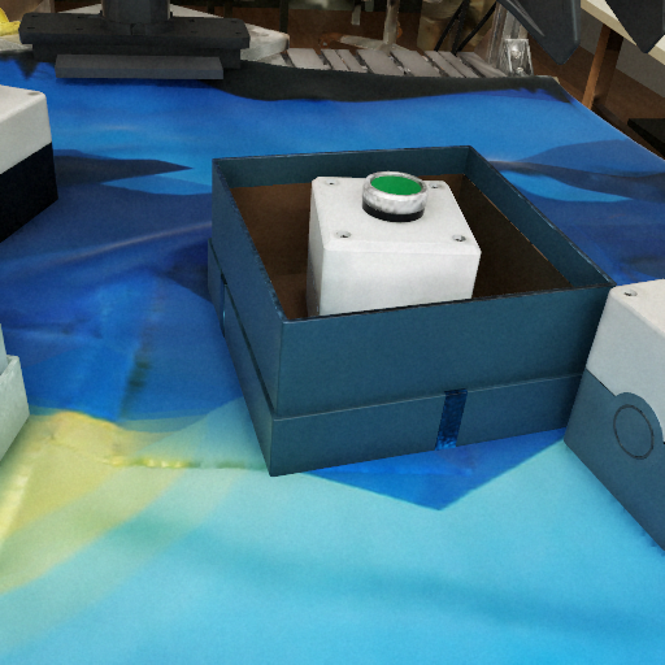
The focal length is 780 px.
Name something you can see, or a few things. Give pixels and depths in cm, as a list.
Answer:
- dark teal box [530,404]: 34.8 cm

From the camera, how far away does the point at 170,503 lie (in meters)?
0.308

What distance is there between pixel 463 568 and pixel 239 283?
0.514 feet

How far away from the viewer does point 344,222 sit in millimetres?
348

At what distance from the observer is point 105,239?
476 millimetres

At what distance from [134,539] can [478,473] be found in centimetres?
14.5

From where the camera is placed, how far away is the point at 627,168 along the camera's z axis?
63.0cm

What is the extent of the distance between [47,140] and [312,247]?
0.680 feet

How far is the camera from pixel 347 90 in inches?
28.83

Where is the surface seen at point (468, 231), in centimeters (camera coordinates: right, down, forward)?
(6.1, -4.5, 35.1)

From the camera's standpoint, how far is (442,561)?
0.295 metres

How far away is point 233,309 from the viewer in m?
0.370

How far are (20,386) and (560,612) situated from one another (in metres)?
0.229

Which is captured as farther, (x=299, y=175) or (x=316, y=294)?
(x=299, y=175)

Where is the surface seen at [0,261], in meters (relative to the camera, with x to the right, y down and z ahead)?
(-0.189, -0.040, 0.444)

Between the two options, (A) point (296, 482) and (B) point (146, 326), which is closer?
(A) point (296, 482)

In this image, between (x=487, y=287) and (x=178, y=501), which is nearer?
(x=178, y=501)

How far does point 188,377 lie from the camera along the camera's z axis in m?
0.374
